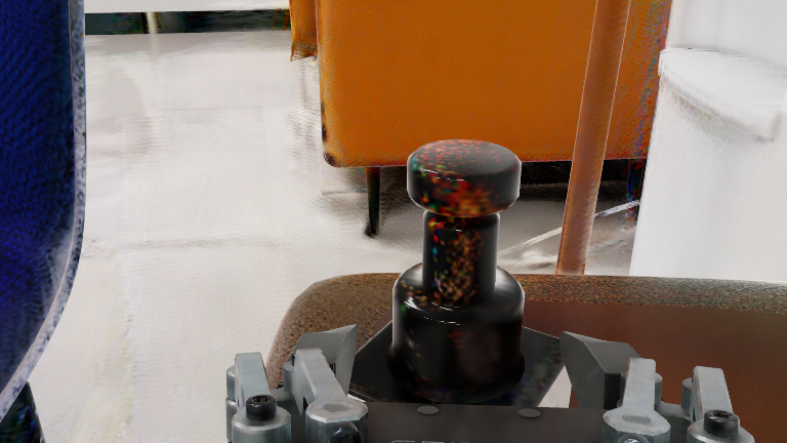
the spot at pixel [2, 156] L/R of the fingertips ... left
distance, fingertips to the spot at pixel [51, 171] (cm) ... 27.5
the spot at pixel [551, 365] from gripper fingertips (cm) ... 3.6
gripper-frame vertical shift to the spot at pixel [2, 156] (cm) ... up: 5.3
camera-to-spot at pixel [2, 156] distance (cm) ... 38.7
